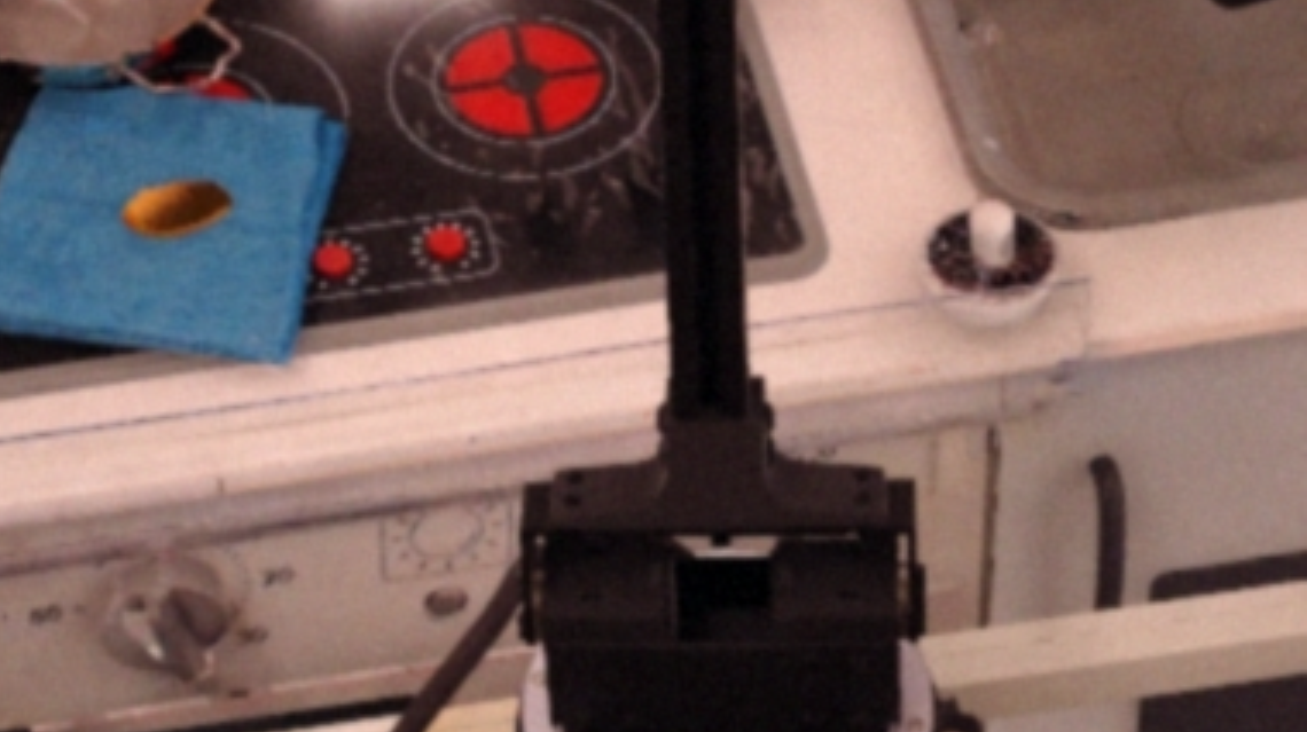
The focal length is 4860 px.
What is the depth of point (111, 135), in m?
1.601
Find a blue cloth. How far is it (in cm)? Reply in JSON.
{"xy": [98, 290], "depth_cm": 155.3}
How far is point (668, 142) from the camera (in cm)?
122.1
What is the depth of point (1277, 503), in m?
1.617
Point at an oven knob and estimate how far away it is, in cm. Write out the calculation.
Pixel: (173, 634)
Edge pixels: (100, 593), (226, 635)
Size in the image = sqrt((226 - 100)**2 + (635 - 593)**2) = 133 px
True size ~ 4.4 cm
Depth = focal length * true size / size in the image = 4860 * 4.4 / 133 = 160.8 cm
